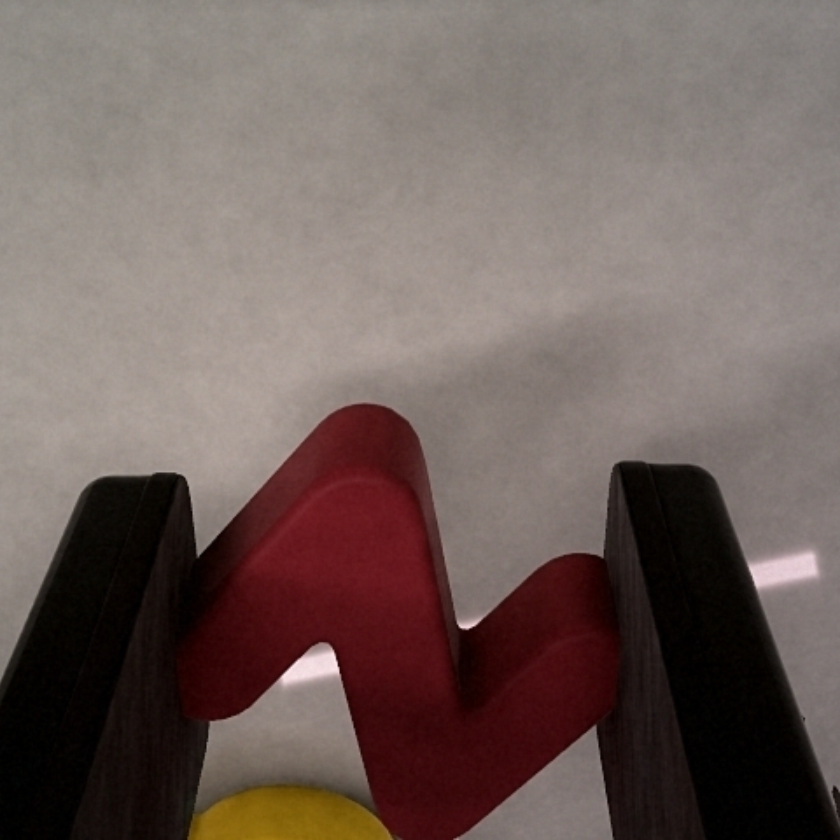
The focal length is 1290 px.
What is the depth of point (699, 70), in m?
0.100
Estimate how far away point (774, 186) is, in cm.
10.6
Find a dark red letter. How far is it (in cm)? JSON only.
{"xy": [515, 678], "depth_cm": 8.0}
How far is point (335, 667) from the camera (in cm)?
13.3
